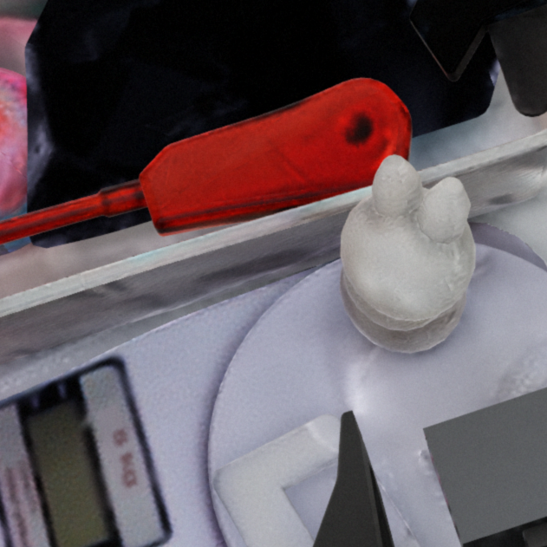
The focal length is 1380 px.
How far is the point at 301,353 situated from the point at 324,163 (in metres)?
0.062

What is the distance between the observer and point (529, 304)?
0.443 metres

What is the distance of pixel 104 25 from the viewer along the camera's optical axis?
18.74 inches

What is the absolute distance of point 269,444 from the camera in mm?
435

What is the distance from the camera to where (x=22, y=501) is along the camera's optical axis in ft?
1.518

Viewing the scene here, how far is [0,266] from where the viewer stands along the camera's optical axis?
1.661ft

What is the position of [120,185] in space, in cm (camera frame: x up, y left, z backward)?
(2.8, 5.0, -45.2)

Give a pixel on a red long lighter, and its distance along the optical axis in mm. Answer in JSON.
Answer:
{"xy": [183, 176], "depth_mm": 445}

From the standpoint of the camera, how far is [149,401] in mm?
463

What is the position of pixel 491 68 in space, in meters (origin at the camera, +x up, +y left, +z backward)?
(0.067, -0.071, -0.451)

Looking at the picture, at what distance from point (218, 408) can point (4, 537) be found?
0.085 m

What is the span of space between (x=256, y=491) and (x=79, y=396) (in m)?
0.077

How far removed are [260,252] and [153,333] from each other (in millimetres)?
48

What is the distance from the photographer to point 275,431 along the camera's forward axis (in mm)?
442

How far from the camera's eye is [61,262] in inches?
19.81
